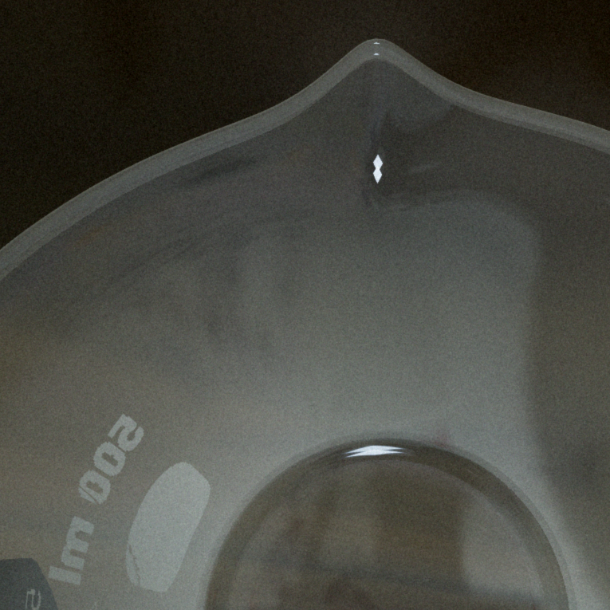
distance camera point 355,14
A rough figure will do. 0.08 m
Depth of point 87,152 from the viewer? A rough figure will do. 0.10 m
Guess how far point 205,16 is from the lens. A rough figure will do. 0.09 m
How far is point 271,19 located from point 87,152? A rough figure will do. 0.03 m
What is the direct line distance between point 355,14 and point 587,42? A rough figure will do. 0.03 m
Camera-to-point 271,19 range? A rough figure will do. 0.09 m
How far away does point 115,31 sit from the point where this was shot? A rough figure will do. 0.09 m
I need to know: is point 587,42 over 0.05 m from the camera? yep
